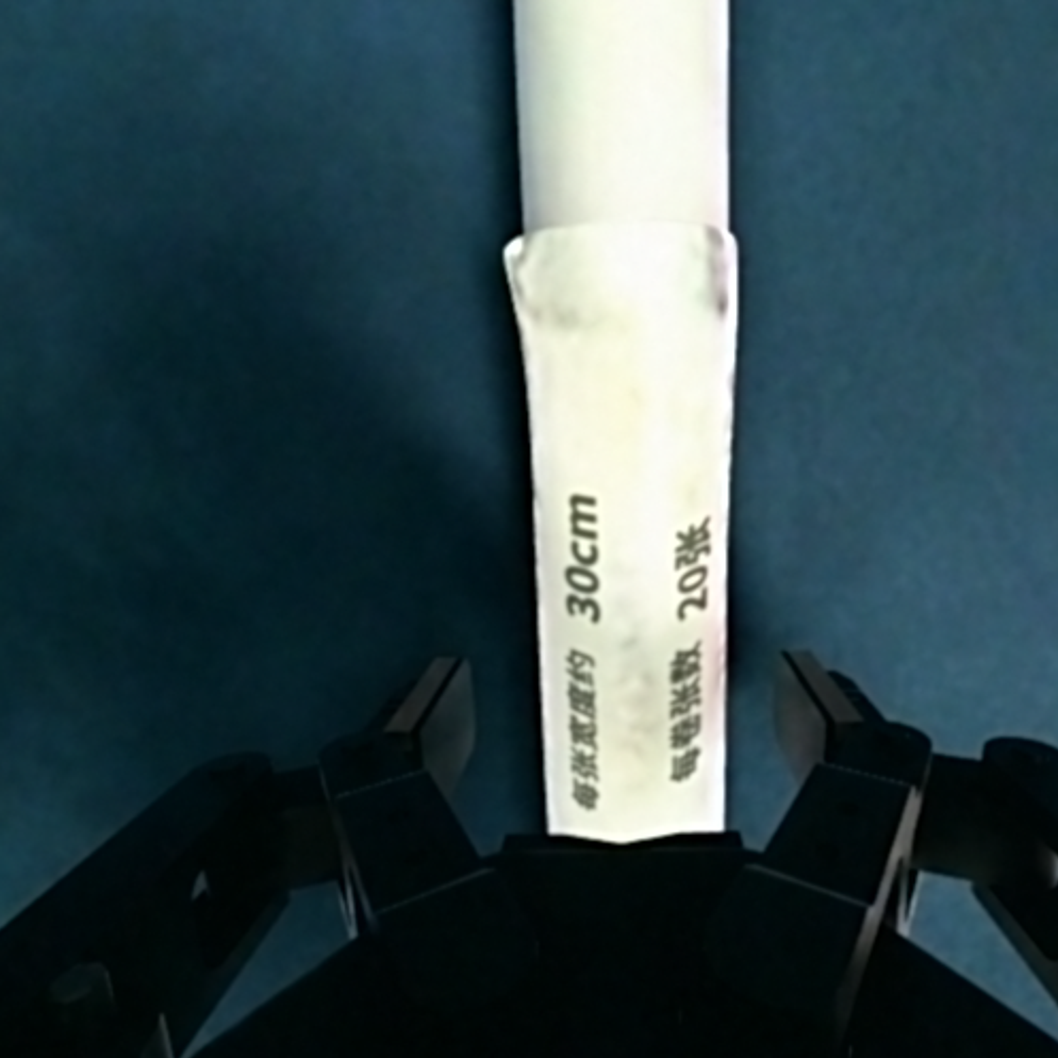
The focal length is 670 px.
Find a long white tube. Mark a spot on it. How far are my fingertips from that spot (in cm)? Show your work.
Where the fingertips would meet: at (623, 698), depth ≈ 15.4 cm
Long white tube: at (622, 633), depth ≈ 13.2 cm
Forward = object depth - fingertip depth = 13.2 - 15.4 = -2.2 cm
Right of the fingertips ≈ -0.1 cm
Down from the fingertips ≈ -1.6 cm
Distance = √(forward² + right² + down²) = √((-2.2)² + (-0.1)² + (-1.6)²) = 2.7 cm
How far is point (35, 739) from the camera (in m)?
0.183
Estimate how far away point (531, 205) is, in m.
0.124
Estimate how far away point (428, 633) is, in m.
0.173
